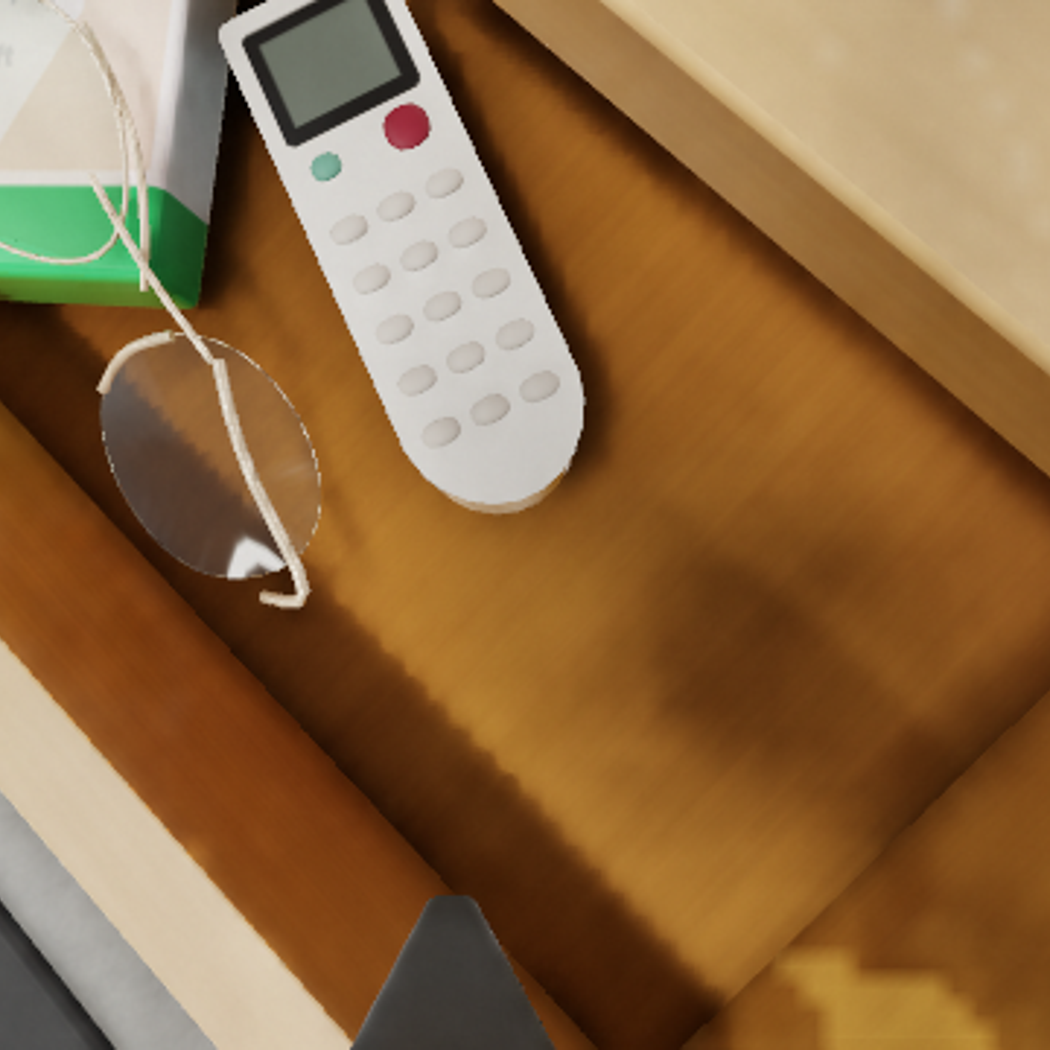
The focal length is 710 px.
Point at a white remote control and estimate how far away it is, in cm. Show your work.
Position in the image: (383, 214)
Opposite edges: (330, 286), (501, 205)
Apparent span = sqrt((501 - 330)^2 + (286 - 205)^2) = 189 px
Physical span ≈ 3.9 cm
Distance from the camera = focal length * physical span / apparent span = 710 * 3.9 / 189 = 14.7 cm
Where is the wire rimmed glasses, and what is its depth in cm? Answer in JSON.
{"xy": [10, 173], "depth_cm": 15.3}
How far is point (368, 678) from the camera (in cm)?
16.8
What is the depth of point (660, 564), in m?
0.162
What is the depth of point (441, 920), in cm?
6.5
